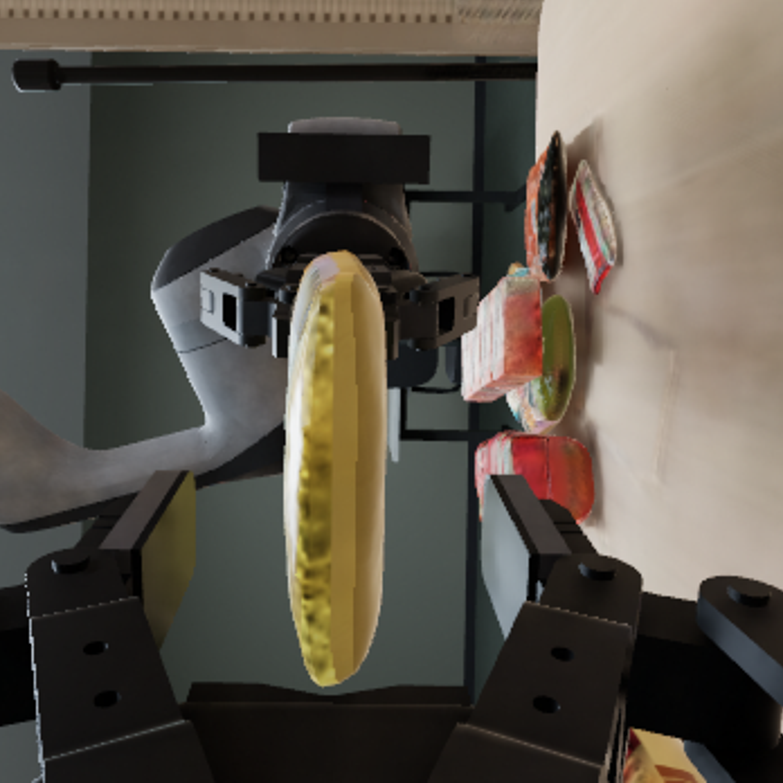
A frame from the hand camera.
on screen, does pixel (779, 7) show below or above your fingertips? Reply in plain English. In the photo, pixel (779, 7) is above the fingertips.
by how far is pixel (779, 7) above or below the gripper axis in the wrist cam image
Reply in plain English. Shift 15.0 cm up to line up.
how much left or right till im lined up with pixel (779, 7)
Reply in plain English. Looks like 20.4 cm right.
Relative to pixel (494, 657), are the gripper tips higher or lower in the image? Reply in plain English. The gripper tips are higher in the image.
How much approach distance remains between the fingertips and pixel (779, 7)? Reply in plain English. Roughly 24.1 cm ahead of the tips.
